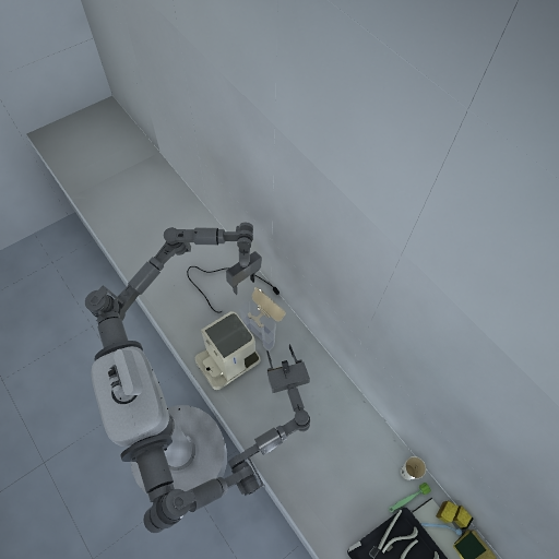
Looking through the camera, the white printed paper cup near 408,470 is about 2.16 meters away.
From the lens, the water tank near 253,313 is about 2.37 meters away.
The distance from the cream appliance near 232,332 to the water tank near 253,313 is 0.25 meters.
